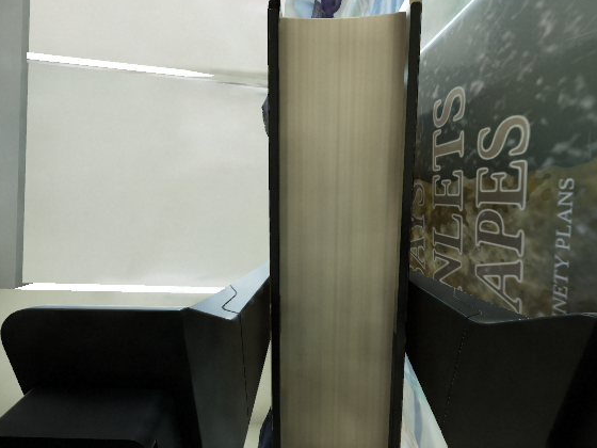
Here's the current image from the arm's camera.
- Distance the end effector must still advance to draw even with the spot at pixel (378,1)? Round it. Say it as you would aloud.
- twelve inches
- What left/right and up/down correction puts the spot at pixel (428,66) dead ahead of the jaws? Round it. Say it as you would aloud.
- right two inches, then up four inches
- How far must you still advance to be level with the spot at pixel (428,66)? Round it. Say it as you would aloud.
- two inches
